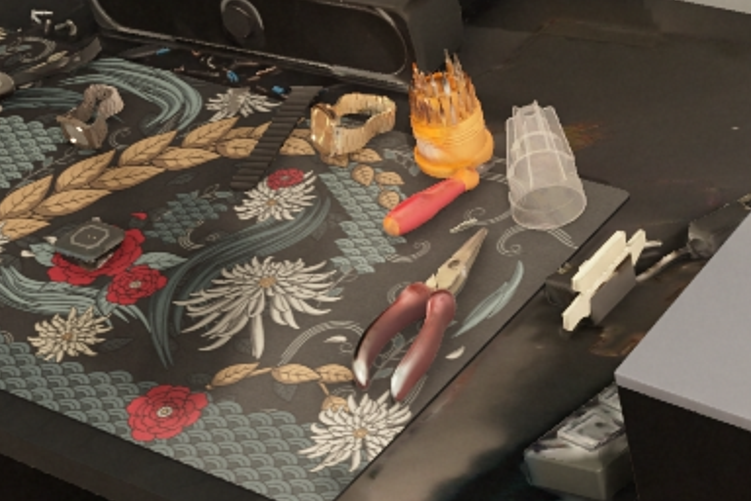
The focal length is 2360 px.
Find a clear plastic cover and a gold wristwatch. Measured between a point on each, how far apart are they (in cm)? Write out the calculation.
Clear plastic cover: at (558, 202), depth ≈ 155.6 cm
Gold wristwatch: at (329, 136), depth ≈ 168.1 cm
Offset across the image ≈ 15.6 cm
Depth offset = 168.1 - 155.6 = 12.5 cm
Distance = √(offset across the image² + depth offset²) = √(15.6² + 12.5²) = 20.0 cm
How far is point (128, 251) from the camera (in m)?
1.659
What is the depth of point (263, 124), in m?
1.758
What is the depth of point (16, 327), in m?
1.614
